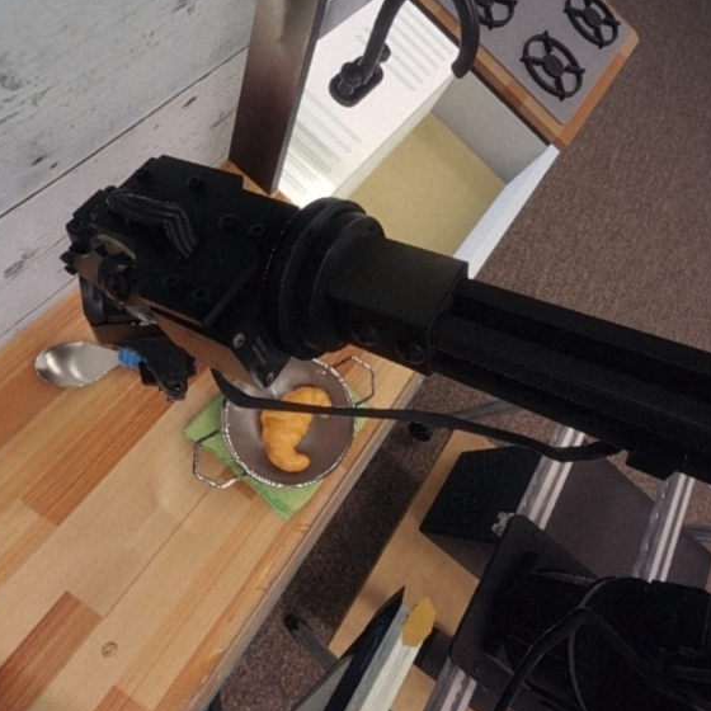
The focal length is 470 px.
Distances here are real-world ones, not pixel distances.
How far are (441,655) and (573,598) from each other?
0.45m

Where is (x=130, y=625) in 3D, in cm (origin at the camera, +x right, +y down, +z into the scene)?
(-14.2, 17.0, 29.8)

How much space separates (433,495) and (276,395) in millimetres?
507

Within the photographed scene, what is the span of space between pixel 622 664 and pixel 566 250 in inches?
46.81

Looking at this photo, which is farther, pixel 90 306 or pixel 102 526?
pixel 102 526

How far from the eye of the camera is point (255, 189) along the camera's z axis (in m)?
0.41

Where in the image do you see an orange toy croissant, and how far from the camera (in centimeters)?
[286, 427], 32.9 centimeters

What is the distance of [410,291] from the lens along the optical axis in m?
0.12

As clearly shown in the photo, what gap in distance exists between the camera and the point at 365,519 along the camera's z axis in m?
0.91

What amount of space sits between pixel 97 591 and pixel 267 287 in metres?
0.28

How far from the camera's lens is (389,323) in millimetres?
118

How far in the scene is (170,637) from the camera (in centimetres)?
30.4

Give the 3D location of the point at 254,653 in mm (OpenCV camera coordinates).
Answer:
(-167, 492, 781)

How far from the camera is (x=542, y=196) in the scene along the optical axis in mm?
1324

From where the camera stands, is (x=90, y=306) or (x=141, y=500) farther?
(x=141, y=500)

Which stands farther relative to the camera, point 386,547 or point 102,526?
point 386,547

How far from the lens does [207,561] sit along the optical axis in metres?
0.32

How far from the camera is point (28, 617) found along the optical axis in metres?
0.28
